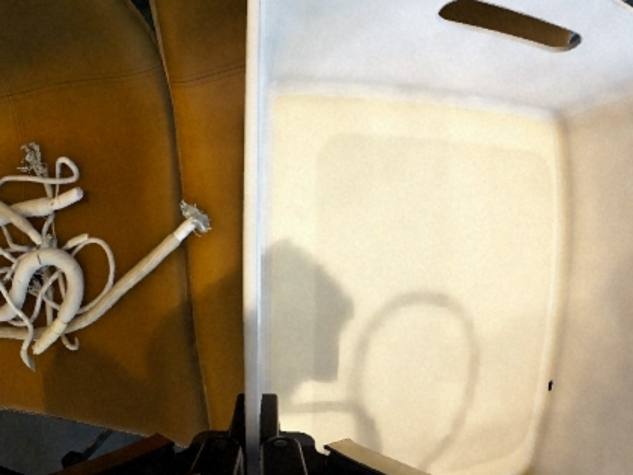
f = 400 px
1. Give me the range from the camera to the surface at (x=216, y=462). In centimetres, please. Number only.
9.4
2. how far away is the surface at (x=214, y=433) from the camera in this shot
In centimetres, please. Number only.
11.8
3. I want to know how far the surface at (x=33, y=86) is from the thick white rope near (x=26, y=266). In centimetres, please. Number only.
20.0
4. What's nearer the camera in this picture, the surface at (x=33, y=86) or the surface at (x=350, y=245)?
surface at (x=350, y=245)
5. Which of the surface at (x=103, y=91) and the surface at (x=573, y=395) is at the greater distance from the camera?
surface at (x=103, y=91)
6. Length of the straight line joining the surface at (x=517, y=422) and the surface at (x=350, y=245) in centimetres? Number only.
24.3
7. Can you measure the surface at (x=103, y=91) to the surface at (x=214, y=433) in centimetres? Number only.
35.5
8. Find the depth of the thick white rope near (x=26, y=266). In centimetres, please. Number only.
33.3
